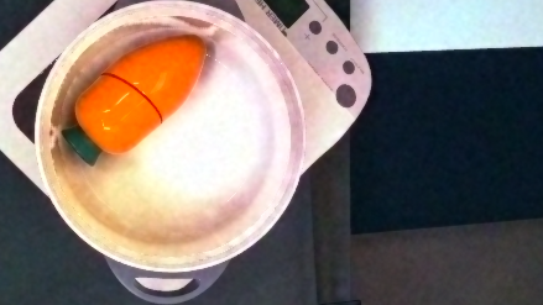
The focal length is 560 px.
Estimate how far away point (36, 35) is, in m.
0.28
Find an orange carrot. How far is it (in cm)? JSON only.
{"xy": [113, 115], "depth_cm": 25.1}
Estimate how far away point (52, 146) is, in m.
0.25
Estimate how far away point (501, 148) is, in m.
0.51
